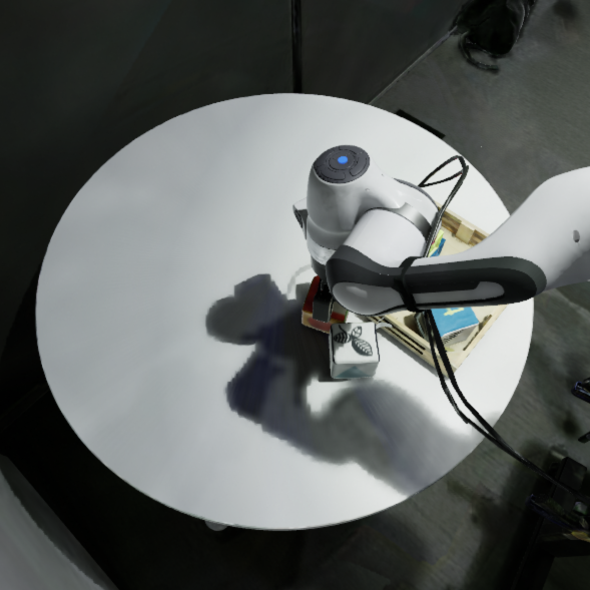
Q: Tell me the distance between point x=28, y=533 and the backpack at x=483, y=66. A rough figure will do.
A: 2.5 m
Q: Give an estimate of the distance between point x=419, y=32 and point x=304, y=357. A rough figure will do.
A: 1.9 m
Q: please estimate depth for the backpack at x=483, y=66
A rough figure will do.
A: 2.4 m
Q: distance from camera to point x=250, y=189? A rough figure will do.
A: 1.2 m
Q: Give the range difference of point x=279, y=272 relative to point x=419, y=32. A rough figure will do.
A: -1.2 m
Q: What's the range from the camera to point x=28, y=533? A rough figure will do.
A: 1.2 m
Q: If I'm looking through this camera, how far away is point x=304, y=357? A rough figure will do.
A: 1.0 m
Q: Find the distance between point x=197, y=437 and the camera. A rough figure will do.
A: 0.9 m
